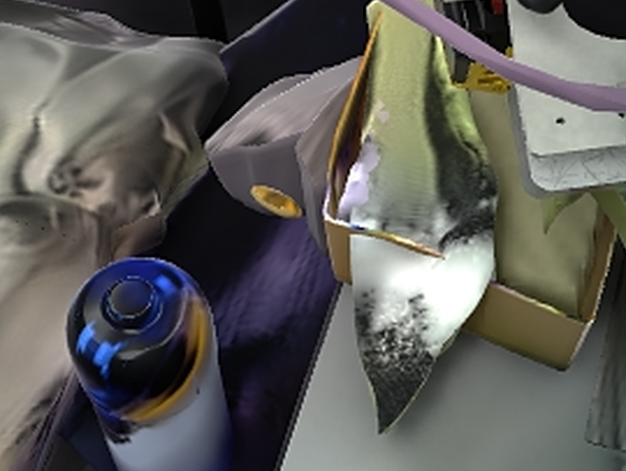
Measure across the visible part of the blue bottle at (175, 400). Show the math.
Physical span: about 6.9 cm
Edges: (97, 415), (224, 391)
Span in the image = sqrt((224 - 97)^2 + (415 - 391)^2) = 129 px
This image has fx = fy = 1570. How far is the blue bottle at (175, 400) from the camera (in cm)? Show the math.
Depth = focal length * physical span / span in the image = 1570 * 6.9 / 129 = 84.0 cm
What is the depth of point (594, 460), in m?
0.623
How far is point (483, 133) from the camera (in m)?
0.679
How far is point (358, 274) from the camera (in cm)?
63.8
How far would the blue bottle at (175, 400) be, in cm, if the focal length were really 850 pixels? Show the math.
Depth = focal length * physical span / span in the image = 850 * 6.9 / 129 = 45.5 cm
